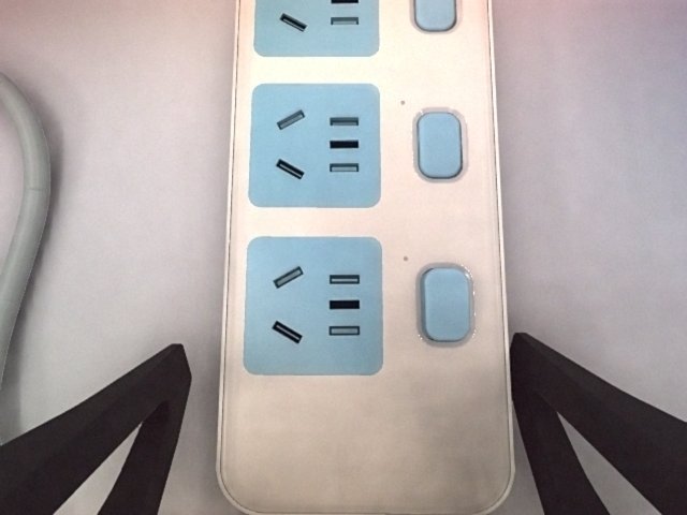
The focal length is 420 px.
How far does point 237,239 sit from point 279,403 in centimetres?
4.2

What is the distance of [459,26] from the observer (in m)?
0.114

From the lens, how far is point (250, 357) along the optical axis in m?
0.102

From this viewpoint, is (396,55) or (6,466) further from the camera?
(396,55)

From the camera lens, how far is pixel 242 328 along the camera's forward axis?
103 mm

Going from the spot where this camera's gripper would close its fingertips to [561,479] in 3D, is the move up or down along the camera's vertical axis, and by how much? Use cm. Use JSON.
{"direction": "down", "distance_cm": 2.2}

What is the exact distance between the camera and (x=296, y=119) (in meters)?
0.112

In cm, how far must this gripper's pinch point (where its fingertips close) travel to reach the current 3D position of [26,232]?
10.8

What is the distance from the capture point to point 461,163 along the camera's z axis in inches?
4.39

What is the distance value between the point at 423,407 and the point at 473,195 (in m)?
0.054

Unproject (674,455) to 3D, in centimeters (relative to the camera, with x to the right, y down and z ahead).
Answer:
(4.8, 2.8, 6.0)

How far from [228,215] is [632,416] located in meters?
0.095

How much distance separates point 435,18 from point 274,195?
0.066 m

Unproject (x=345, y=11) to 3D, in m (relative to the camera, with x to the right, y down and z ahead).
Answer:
(0.000, -0.068, 0.115)

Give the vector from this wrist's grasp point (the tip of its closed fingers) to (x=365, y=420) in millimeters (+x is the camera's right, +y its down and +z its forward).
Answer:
(4, 12, -16)

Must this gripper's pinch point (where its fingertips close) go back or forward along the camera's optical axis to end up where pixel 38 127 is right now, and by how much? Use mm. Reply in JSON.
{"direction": "forward", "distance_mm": 18}

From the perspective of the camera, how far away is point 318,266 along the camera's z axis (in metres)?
0.105

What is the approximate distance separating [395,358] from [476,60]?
82 millimetres

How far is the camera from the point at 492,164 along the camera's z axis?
10.9 centimetres

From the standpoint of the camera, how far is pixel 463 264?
10.5cm

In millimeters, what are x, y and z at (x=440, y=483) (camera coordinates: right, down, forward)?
(23, 53, 98)

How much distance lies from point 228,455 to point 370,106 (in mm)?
95

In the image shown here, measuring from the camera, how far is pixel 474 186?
0.108 m

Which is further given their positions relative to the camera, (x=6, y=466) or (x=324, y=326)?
(x=324, y=326)
